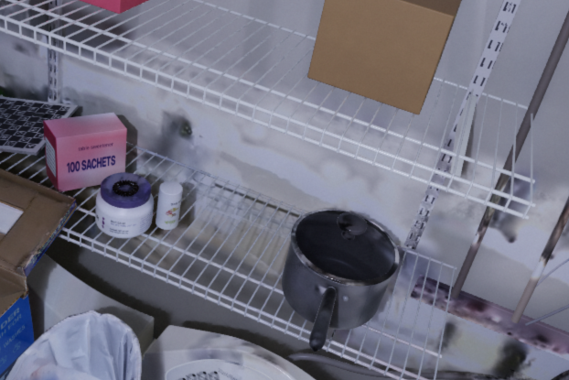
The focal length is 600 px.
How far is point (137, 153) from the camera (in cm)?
136.1
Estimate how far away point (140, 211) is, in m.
1.07
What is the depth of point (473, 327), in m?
1.28
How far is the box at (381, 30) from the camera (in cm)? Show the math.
Actual span ≈ 18.1 cm
Endpoints: (322, 11), (442, 51)
Apparent span = √((442 - 322)² + (51 - 11)²) = 126 px
Depth = focal length · actual span / apparent span = 600 · 18.1 / 126 = 86.2 cm
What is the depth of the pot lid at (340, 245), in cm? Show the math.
Actual span ≈ 18.7 cm
Endpoints: (291, 229), (397, 265)
Apparent span = √((397 - 291)² + (265 - 229)²) = 112 px
Depth = focal length · actual span / apparent span = 600 · 18.7 / 112 = 100.2 cm
